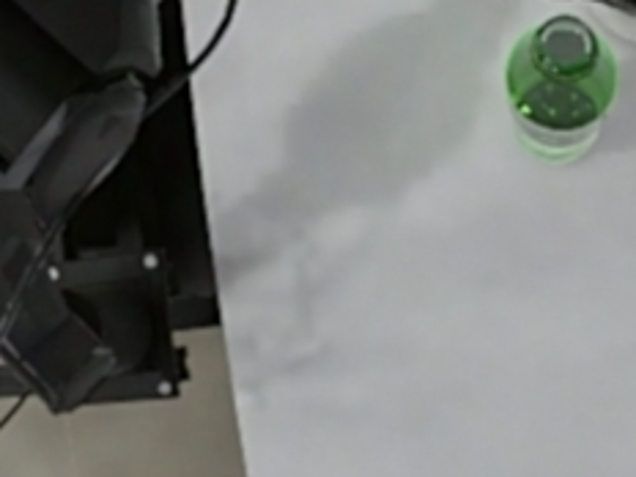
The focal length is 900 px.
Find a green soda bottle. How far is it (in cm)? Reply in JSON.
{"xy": [544, 72], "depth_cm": 40.7}
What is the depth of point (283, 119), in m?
0.657
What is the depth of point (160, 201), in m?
1.259
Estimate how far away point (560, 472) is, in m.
0.640
